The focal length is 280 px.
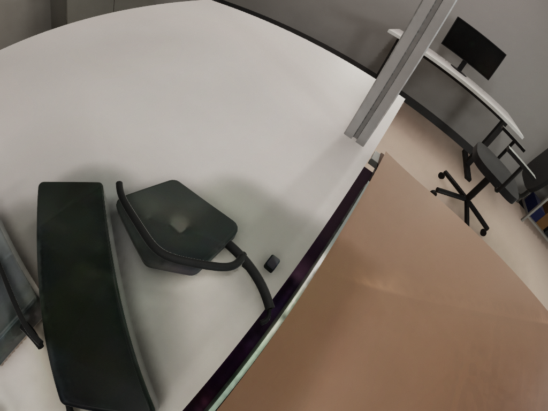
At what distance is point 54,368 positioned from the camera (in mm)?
111

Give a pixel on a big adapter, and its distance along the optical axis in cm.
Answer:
[81,244], 16.6 cm

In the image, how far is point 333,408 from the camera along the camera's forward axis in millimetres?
176

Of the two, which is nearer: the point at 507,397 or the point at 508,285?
the point at 507,397

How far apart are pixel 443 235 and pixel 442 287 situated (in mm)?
93

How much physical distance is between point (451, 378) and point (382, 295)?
134 millimetres

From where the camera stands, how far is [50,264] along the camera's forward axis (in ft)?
0.485

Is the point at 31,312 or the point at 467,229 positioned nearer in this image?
the point at 31,312

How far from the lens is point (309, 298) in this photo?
0.225 metres

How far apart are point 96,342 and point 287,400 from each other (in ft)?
0.463

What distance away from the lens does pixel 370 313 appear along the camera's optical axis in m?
0.239

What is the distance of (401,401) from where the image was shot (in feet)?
0.622

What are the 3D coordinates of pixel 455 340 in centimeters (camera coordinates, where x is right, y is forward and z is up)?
(21.2, 24.6, -15.7)

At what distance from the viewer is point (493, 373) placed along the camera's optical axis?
22.8 centimetres

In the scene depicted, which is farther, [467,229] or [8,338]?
[467,229]

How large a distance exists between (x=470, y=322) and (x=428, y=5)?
412mm

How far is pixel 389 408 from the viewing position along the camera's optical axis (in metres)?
0.184

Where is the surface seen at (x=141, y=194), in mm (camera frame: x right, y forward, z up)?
(-125, 238, 10)
